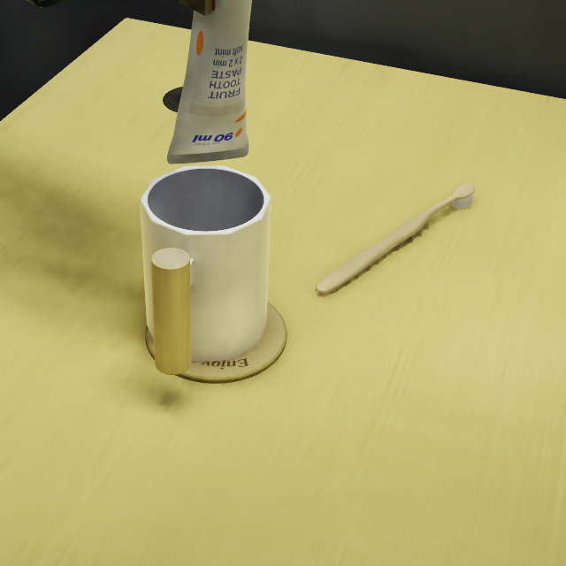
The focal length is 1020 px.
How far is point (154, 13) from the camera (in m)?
1.167
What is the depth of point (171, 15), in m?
1.159
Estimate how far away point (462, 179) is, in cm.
89.5
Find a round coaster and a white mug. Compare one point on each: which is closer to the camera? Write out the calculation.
Round coaster: at (205, 371), depth ~ 67.9 cm
White mug: at (188, 273), depth ~ 60.0 cm
Depths: 60.0 < 67.9
Answer: white mug
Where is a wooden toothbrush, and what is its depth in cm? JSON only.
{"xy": [339, 277], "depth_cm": 76.1}
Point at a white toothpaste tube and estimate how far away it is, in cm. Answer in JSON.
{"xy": [216, 80], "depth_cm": 57.6}
